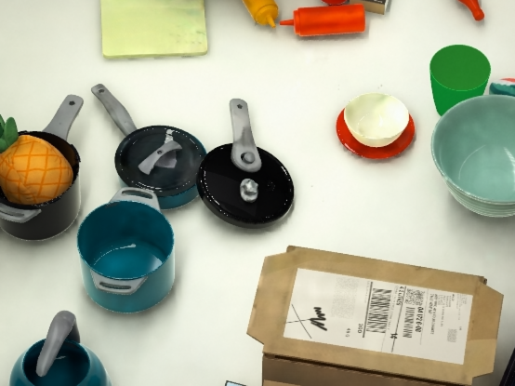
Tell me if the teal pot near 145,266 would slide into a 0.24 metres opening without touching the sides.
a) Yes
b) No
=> a) Yes
